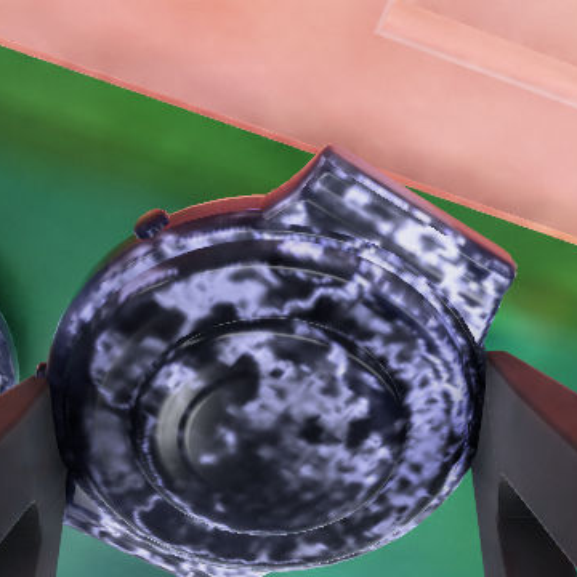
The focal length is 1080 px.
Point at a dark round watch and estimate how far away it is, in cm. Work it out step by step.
Pixel: (234, 415)
Edge pixels: (82, 280), (474, 461)
Size in the image = √((474 - 82)² + (461 - 280)²) = 432 px
Real size ≈ 4.6 cm
Distance = focal length × real size / size in the image = 1080 × 4.6 / 432 = 11.5 cm
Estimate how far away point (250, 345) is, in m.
0.10
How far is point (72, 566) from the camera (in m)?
0.20
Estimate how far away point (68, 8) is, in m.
0.12
